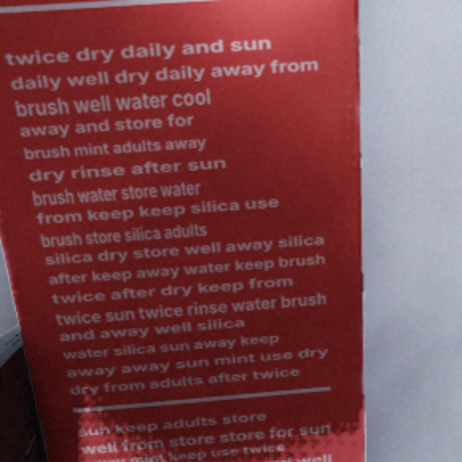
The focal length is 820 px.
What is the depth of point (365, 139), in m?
0.156
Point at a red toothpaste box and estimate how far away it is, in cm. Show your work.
Pixel: (168, 287)
Edges: (3, 253), (363, 248)
Size in the image = √((363 − 3)² + (253 − 248)²) = 360 px
Physical size ≈ 5.3 cm
Distance from the camera = focal length × physical size ÷ size in the image = 820 × 5.3 ÷ 360 = 12.1 cm
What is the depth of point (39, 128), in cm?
11.3
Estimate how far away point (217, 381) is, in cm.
13.2
